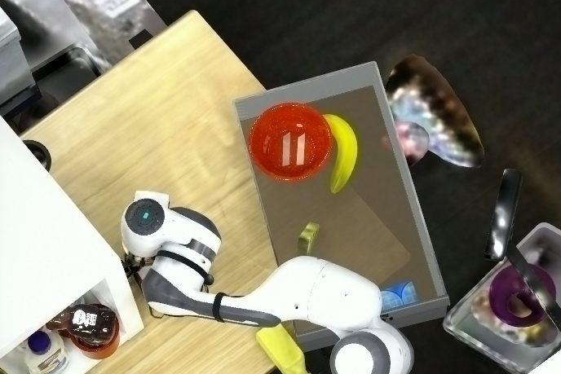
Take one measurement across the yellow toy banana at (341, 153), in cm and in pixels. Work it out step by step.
Real size: about 13.6 cm
Endpoints: (338, 116), (345, 183)
Apparent size = sqrt((345 - 338)^2 + (183 - 116)^2) = 67 px
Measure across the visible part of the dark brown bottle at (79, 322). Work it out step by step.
Real size: about 6.2 cm
Endpoints: (77, 337), (84, 303)
Apparent size = sqrt((84 - 77)^2 + (337 - 303)^2) = 35 px
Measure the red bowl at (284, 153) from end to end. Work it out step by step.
Real size: about 15.9 cm
Endpoints: (248, 141), (332, 141)
Apparent size = 332 - 248 = 84 px
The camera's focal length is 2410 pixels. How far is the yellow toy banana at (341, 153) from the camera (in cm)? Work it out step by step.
Distance from the camera = focal length * real size / apparent size = 2410 * 13.6 / 67 = 489.2 cm
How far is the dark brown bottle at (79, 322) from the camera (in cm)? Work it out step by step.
Distance from the camera = focal length * real size / apparent size = 2410 * 6.2 / 35 = 426.9 cm
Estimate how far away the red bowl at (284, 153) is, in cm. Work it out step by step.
Distance from the camera = focal length * real size / apparent size = 2410 * 15.9 / 84 = 456.2 cm
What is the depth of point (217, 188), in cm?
461.1
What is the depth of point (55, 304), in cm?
410.2
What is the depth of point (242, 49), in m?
5.84
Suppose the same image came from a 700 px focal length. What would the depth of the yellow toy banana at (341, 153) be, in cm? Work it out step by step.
Distance from the camera = focal length * real size / apparent size = 700 * 13.6 / 67 = 142.1 cm
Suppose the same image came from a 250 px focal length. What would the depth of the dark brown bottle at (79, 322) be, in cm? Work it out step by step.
Distance from the camera = focal length * real size / apparent size = 250 * 6.2 / 35 = 44.3 cm
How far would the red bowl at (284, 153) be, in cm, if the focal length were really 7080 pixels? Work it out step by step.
Distance from the camera = focal length * real size / apparent size = 7080 * 15.9 / 84 = 1340.1 cm
